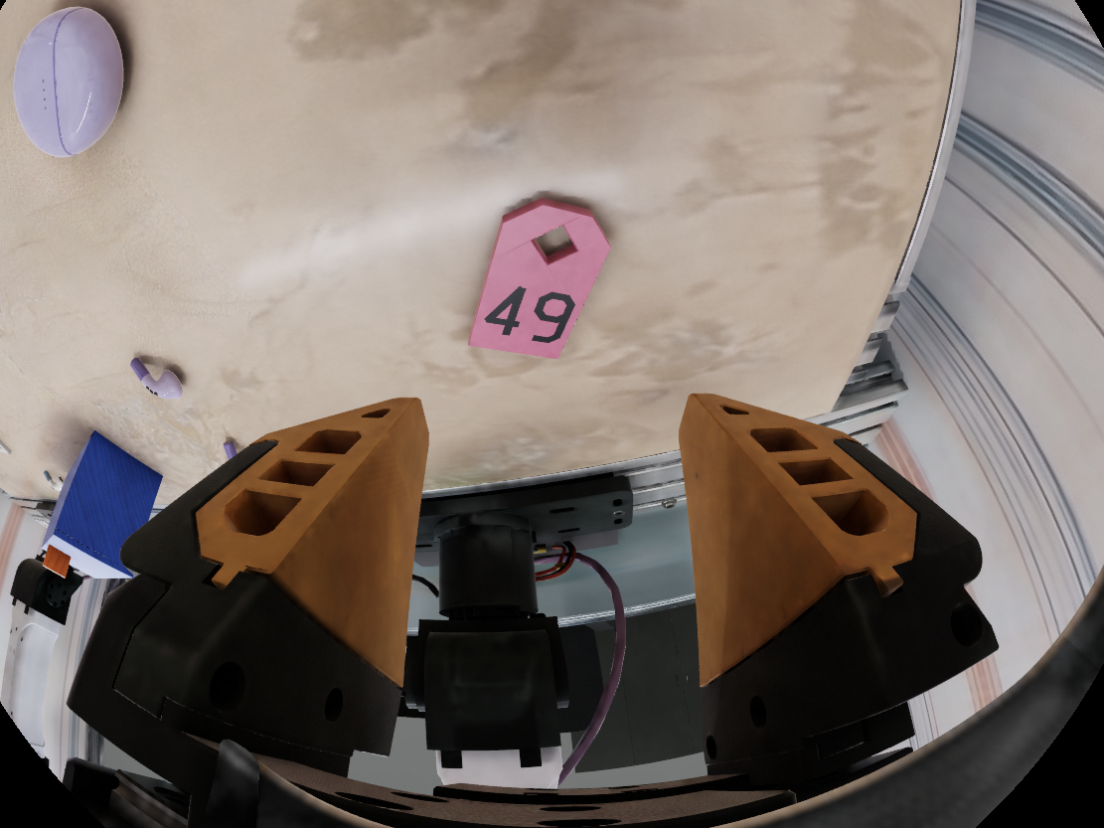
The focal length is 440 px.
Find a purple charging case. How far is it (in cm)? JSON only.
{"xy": [107, 105], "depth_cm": 6.9}
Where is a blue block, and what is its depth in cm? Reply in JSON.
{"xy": [81, 531], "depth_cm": 16.0}
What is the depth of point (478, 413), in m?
0.21
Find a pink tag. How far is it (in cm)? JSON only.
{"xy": [507, 313], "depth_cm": 15.5}
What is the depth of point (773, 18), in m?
0.09
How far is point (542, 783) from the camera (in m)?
0.14
